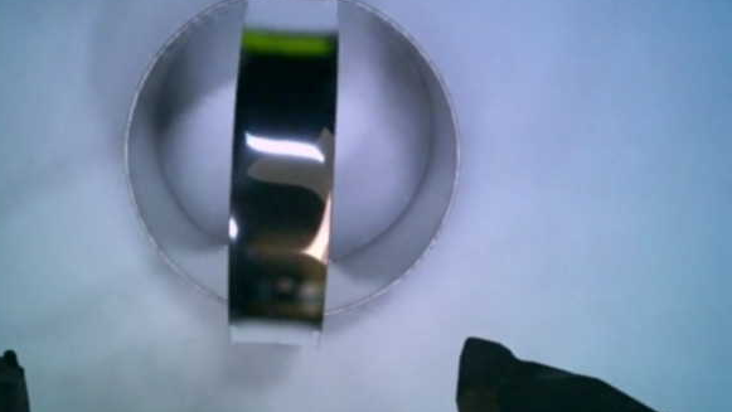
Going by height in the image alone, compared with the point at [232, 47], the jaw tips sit lower.
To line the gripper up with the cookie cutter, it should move 1 mm to the right and 14 mm up.
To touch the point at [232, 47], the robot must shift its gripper 12 mm to the left, 8 mm up and 115 mm forward.
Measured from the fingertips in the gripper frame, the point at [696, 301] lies 98 mm to the right, 53 mm down and 106 mm forward.
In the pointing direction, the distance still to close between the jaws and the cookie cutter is 39 mm.
